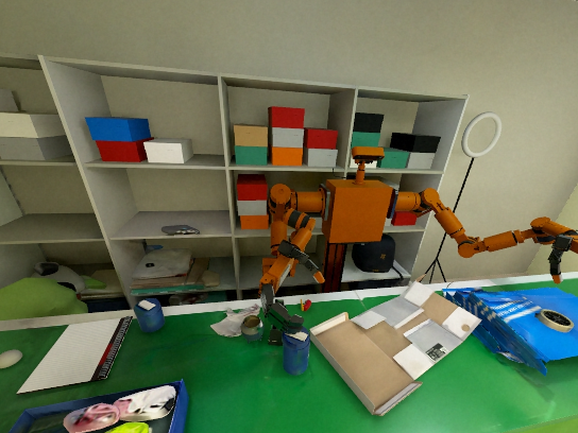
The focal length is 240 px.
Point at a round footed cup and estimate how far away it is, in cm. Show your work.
Position in the image: (254, 330)
Opposite edges: (249, 315), (255, 340)
Span in pixels = √((255 - 249)² + (340 - 315)²) = 26 px
Physical span ≈ 9.1 cm
Distance from the camera = focal length × physical span / span in pixels = 240 × 9.1 / 26 = 84.0 cm
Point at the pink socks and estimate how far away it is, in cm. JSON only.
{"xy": [91, 417], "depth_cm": 53.0}
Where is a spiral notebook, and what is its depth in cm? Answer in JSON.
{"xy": [96, 354], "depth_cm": 78.9}
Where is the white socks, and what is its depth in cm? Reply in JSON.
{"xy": [160, 400], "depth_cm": 58.5}
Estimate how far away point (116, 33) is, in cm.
147.0
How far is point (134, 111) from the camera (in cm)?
165.3
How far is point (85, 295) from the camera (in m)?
1.716
